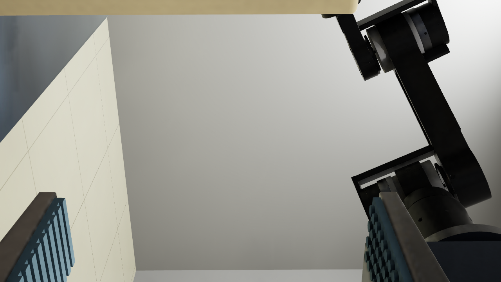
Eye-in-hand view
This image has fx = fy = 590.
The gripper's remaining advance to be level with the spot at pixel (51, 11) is 102mm.
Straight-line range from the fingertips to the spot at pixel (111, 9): 120mm.
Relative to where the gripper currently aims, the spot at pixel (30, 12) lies 87mm to the left and 35mm up.
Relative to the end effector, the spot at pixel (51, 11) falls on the left.
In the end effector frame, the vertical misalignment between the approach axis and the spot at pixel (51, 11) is 36mm up.
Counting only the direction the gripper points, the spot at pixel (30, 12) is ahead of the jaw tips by 102mm.
